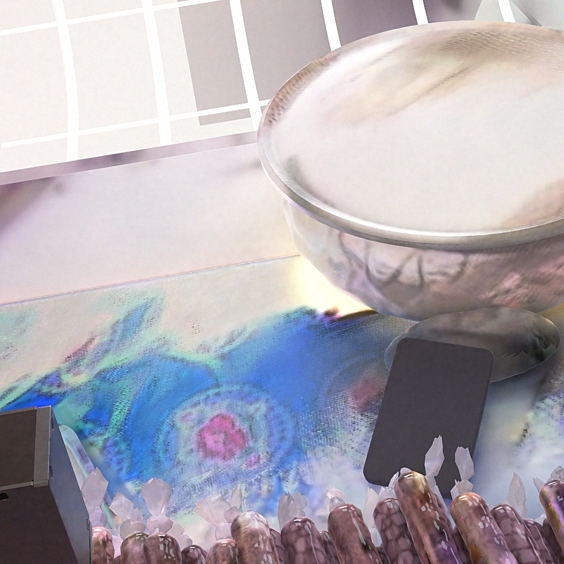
Measured from the camera, the closer of the filled bag near (250, 543) and the round lidded container near (455, 150) is the filled bag.
Measured from the camera, the closer of the point at (421, 554) and the point at (489, 264) is the point at (421, 554).
Measured from the camera, the closer of the point at (157, 536) and the point at (330, 238) is the point at (157, 536).
Measured from the camera, the closer of the point at (421, 209) and the point at (285, 96) is the point at (421, 209).
Relative to the camera, the point at (525, 245) sits at a depth of 85 cm.
In the real scene, the filled bag near (250, 543) and the round lidded container near (455, 150) are separated by 40 cm, point to point.
The vector from the point at (421, 554) to the point at (157, 536) has a length of 14 cm.
